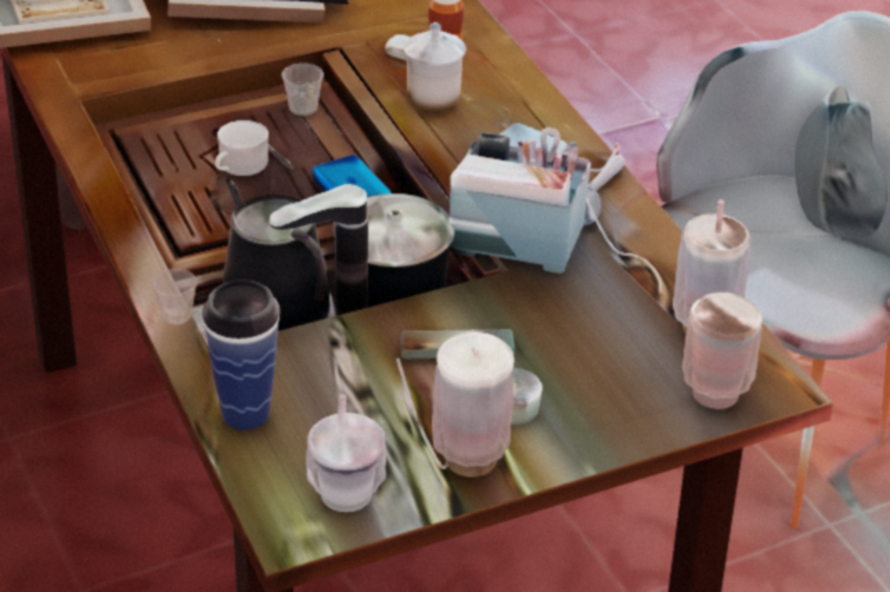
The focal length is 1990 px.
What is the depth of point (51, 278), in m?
3.57
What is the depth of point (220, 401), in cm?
249.0
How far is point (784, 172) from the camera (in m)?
3.58
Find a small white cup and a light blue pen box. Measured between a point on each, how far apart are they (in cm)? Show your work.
Small white cup: at (242, 155), depth: about 299.9 cm
Light blue pen box: at (537, 230), depth: about 276.0 cm
Gap across the image: about 45.7 cm
Depth gap = 299.9 - 276.0 = 23.9 cm
Straight-line distance = sqrt(gap across the image^2 + depth gap^2) = sqrt(45.7^2 + 23.9^2) = 51.6 cm
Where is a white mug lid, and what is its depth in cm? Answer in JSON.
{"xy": [442, 50], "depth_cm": 306.7}
